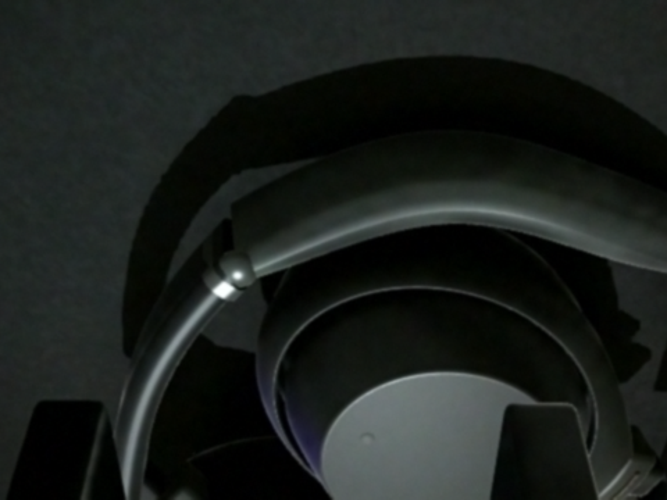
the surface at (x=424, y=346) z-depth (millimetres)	203
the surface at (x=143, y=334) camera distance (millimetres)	219
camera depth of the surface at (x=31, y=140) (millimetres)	221
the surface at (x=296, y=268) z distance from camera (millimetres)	230
